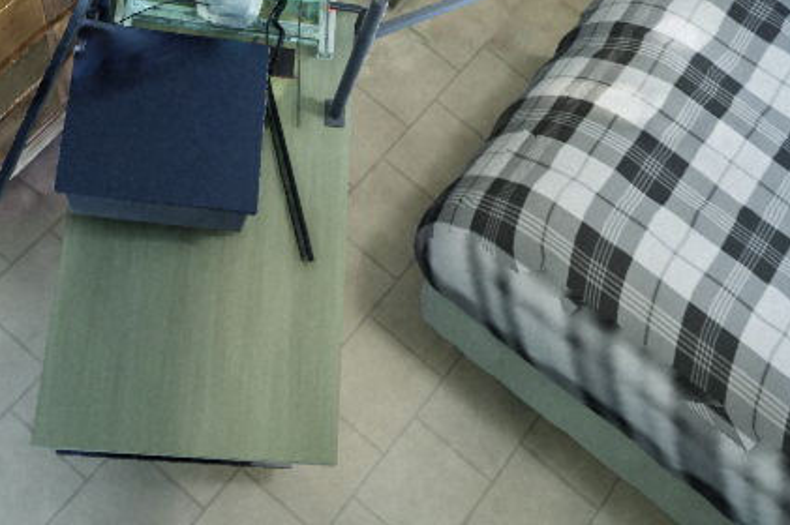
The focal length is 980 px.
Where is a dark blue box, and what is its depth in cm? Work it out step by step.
Position in the image: (166, 104)
Edge pixels: (65, 114), (262, 142)
Apparent size = √((262 - 65)² + (142 - 114)²) = 199 px
Actual size ≈ 40.2 cm
Distance = focal length · actual size / apparent size = 980 · 40.2 / 199 = 198.0 cm
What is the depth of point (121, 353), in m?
2.011
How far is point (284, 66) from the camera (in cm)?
233.0
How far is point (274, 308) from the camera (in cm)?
210.7
